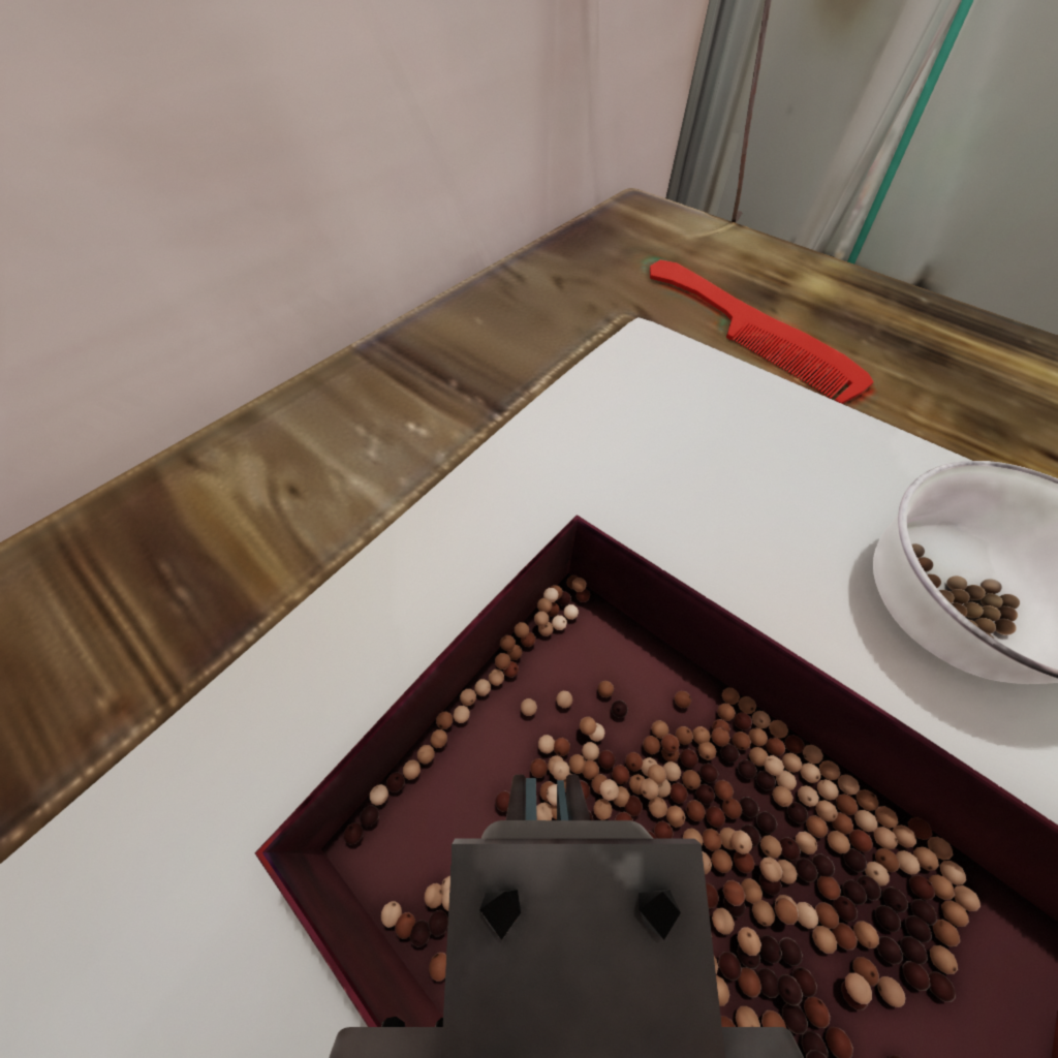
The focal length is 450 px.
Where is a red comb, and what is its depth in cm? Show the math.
Pixel: (686, 279)
Opposite edges: (650, 266), (863, 392)
Apparent size = √((863 - 650)² + (392 - 266)²) = 247 px
Actual size ≈ 22.6 cm
Distance from the camera = focal length · actual size / apparent size = 450 · 22.6 / 247 = 41.2 cm
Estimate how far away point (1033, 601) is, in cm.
24.3
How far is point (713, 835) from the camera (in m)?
0.19
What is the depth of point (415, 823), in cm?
19.8
